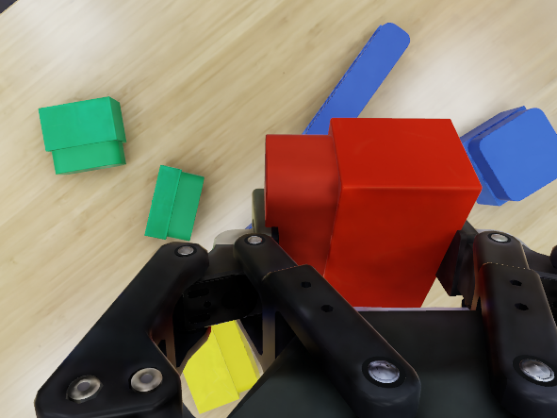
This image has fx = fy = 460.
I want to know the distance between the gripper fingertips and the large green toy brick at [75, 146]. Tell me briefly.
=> roughly 0.297 metres
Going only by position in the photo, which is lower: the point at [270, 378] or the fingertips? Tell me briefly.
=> The point at [270, 378] is lower in the photo.
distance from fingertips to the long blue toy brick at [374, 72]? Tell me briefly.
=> I'd put it at 0.247 metres.
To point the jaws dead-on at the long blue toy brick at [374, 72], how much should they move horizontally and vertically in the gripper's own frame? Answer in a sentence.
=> Move the gripper 0.065 metres to the right and 0.020 metres up.
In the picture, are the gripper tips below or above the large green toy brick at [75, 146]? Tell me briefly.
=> In the picture, the gripper tips are below the large green toy brick at [75, 146].
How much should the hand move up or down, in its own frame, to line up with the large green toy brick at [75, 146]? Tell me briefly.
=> The gripper should go 0.041 metres down.
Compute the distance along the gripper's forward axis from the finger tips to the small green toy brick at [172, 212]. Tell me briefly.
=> 0.203 metres.
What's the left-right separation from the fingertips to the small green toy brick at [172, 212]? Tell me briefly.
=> 0.108 metres to the left.
